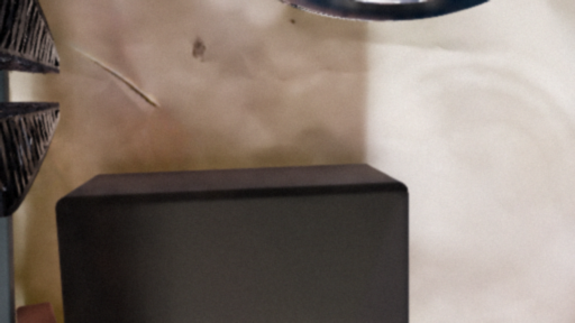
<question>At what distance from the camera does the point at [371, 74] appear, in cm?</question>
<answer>Around 21.8 centimeters</answer>
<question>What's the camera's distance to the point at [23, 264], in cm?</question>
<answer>Around 22.0 centimeters</answer>
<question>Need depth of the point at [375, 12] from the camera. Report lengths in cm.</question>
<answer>Around 17.5 centimeters</answer>
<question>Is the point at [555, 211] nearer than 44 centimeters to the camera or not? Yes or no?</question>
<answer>Yes</answer>
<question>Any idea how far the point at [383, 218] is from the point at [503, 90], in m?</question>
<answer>Around 0.089 meters</answer>
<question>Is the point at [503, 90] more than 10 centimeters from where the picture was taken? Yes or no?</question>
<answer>Yes</answer>
